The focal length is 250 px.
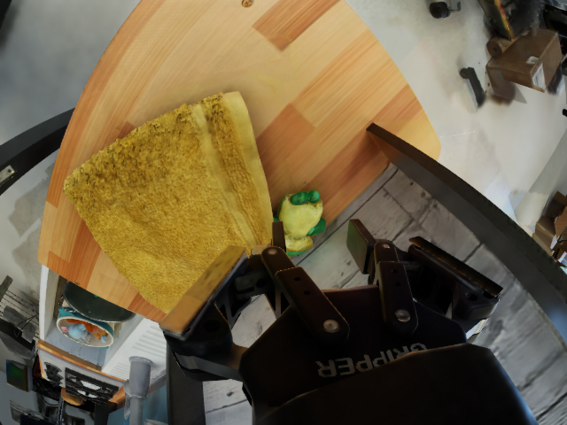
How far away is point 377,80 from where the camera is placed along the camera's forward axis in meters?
0.173

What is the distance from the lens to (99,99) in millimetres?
136

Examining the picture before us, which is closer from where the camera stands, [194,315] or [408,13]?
[194,315]

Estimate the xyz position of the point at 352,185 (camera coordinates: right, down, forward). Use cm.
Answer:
(6.4, -2.5, 22.7)

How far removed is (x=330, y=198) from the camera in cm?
23.0

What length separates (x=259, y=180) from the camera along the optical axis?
181mm

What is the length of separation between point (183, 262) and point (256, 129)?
13.0 cm

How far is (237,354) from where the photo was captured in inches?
2.90

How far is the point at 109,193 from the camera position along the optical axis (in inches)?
6.23

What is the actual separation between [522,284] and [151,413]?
0.522 metres

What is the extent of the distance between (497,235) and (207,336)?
0.138 meters

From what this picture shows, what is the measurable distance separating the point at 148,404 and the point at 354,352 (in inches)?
19.15

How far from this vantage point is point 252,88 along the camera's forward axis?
16.2 cm

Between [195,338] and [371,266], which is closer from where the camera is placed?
[195,338]

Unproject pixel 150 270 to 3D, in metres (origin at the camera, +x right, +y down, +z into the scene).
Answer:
(-0.125, 0.054, 0.205)

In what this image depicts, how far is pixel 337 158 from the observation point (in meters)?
0.207

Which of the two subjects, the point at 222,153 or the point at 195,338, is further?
the point at 222,153
